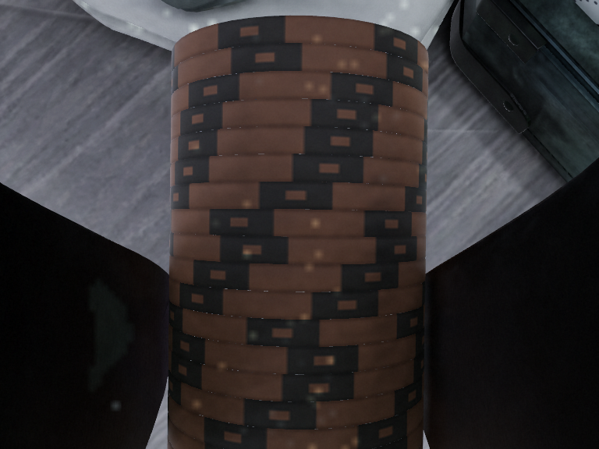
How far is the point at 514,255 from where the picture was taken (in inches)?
1.88

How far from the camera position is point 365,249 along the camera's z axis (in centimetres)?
6.7

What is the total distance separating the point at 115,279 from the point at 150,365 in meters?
0.02

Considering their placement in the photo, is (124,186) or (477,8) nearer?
(477,8)

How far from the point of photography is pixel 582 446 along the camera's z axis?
0.125ft

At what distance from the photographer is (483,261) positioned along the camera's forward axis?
5.7 centimetres

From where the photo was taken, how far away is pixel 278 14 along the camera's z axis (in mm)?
161

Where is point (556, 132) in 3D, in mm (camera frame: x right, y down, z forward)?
(82, -30, 173)

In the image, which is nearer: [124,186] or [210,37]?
[210,37]

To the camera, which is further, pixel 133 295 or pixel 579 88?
pixel 579 88

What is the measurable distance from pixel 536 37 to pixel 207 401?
135 millimetres

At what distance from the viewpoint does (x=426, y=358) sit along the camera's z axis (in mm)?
79

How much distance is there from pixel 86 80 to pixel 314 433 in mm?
186

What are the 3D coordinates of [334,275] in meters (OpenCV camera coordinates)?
(0.004, 0.006, 0.066)

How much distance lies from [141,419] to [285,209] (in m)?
0.04

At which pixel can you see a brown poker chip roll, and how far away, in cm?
[258, 157], 6.6 cm

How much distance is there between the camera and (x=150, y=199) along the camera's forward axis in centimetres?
20.5

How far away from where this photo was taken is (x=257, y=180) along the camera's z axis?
0.216ft
